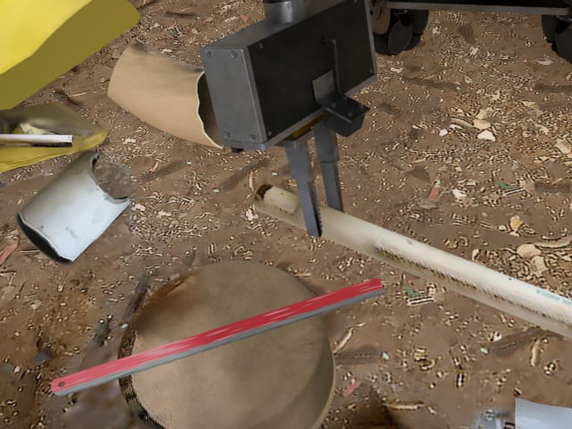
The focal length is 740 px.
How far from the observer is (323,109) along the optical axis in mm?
590

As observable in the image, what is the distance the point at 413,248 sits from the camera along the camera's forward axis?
1.954 ft

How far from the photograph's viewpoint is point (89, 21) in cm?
109.6

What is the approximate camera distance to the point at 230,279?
2.197ft

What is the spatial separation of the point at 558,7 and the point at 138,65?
0.49m

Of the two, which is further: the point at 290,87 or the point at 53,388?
the point at 53,388

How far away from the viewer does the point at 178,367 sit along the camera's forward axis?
23.94 inches

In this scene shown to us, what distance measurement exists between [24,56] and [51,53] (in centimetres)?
8.8

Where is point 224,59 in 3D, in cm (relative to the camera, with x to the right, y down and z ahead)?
(-4.3, -11.0, 52.2)

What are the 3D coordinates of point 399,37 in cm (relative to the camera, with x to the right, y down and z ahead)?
(13.7, -21.5, 89.6)

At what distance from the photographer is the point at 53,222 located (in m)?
0.77

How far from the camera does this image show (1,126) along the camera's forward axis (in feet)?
3.28

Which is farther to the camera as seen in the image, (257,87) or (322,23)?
(322,23)

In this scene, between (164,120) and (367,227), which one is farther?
(164,120)

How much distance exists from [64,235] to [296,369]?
316 millimetres

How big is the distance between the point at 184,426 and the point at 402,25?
0.55m

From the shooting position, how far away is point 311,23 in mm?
561
